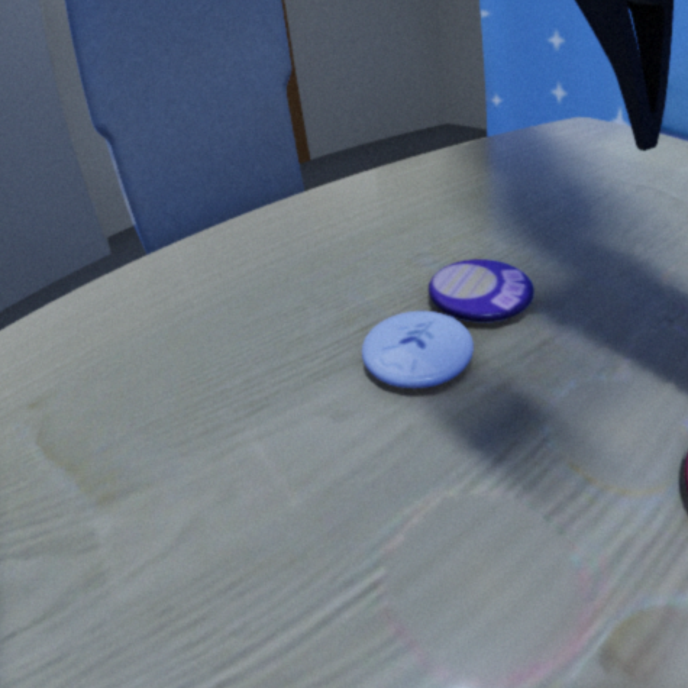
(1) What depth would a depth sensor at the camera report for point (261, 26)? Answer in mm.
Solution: approximately 301 millimeters
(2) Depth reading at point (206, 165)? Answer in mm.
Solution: approximately 343 millimeters
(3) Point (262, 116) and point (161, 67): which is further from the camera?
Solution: point (262, 116)
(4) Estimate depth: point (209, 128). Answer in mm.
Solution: approximately 327 millimeters
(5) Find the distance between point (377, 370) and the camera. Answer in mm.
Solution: approximately 160 millimeters
